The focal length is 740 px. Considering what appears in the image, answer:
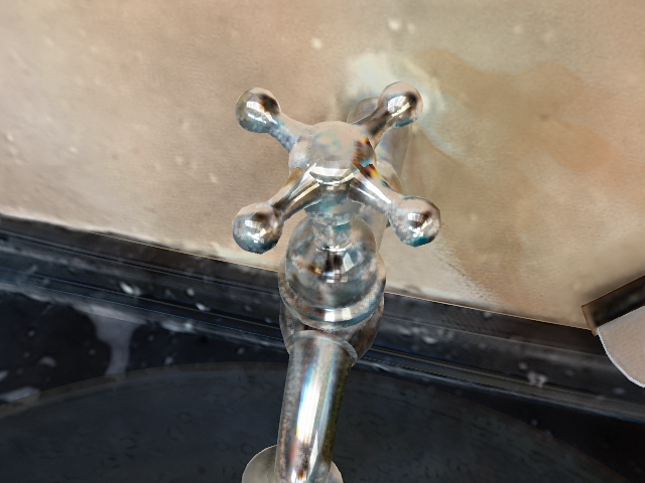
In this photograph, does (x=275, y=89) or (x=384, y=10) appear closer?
(x=384, y=10)

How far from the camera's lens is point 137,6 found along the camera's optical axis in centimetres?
22.2

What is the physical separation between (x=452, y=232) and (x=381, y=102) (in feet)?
0.438

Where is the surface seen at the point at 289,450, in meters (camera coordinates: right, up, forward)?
(-0.008, -0.048, 0.171)

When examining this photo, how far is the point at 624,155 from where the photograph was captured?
231 mm

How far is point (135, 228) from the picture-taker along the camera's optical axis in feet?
1.013

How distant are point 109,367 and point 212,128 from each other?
0.119m

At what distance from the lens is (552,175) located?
0.243 metres

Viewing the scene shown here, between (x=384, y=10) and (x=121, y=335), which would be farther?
(x=121, y=335)

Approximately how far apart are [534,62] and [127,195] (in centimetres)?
16.3

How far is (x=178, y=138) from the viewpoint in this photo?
262 millimetres

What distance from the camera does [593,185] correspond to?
0.243m

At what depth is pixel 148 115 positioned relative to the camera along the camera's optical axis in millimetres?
256

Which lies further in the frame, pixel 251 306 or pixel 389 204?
pixel 251 306

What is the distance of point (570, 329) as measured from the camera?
0.298 metres

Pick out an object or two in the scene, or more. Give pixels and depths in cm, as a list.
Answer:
- silver tap handle [336,157]: 13.7 cm

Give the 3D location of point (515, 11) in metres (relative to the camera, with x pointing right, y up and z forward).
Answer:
(0.052, 0.062, 0.200)

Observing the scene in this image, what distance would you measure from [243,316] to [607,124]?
16.4cm
